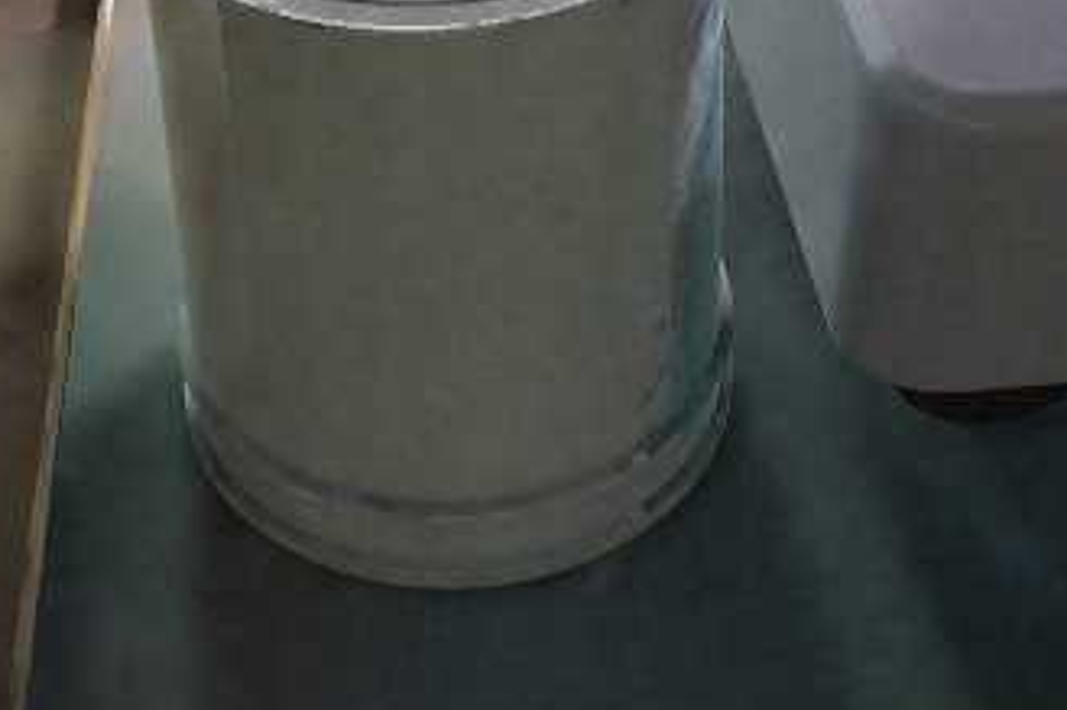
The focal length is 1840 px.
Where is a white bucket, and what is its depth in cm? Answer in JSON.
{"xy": [338, 98], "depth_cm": 82.2}
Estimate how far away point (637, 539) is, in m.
1.02
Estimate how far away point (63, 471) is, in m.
1.08
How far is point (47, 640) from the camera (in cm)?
98.6
